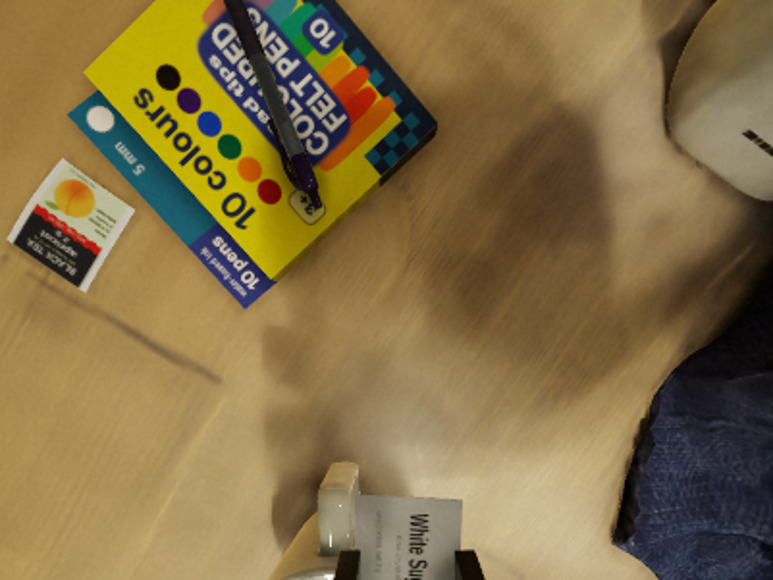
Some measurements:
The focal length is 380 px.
What up/down adjustment of the end effector, in its own frame, centers it on the tea packet at (74, 249) in cm? Digits only. Count down as positive.

-13.6

What up/down adjustment of the end effector, in its own frame, centers it on the dark pen at (236, 6) in cm? Digits only. Count down as positive.

-26.4

Tell me the distance between the camera and the dark pen at (236, 6). (Unit: cm) Digits only.

20.9

find the forward offset of the tea packet at (74, 249) from the fingertips along the tool axis
(Unit: cm) Digits only.

11.5

